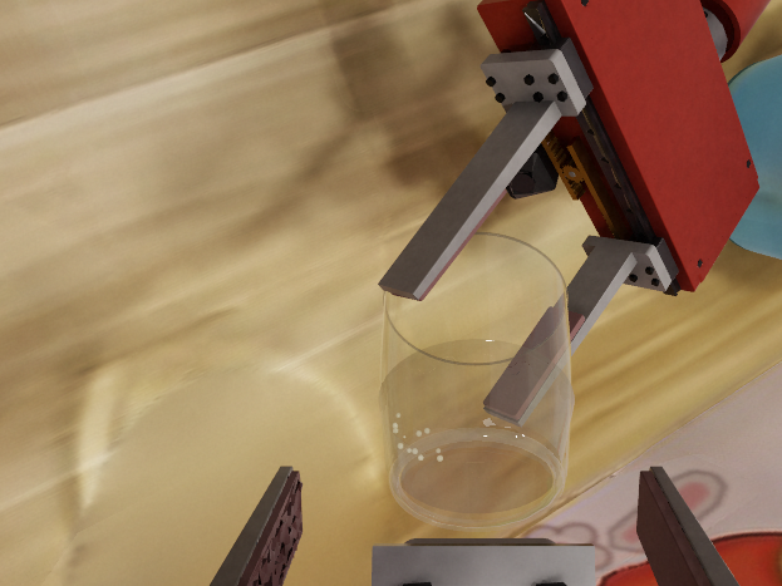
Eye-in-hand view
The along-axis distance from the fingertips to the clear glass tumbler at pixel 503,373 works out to 31 mm.
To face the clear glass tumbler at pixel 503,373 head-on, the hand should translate 11 mm right and 26 mm up.
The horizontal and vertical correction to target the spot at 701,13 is 99 mm right and 146 mm up.
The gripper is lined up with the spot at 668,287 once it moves 96 mm right and 23 mm up.
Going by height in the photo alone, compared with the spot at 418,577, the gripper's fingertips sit higher.
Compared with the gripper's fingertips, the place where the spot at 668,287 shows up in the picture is higher.
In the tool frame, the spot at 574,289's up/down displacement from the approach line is 28 mm up.
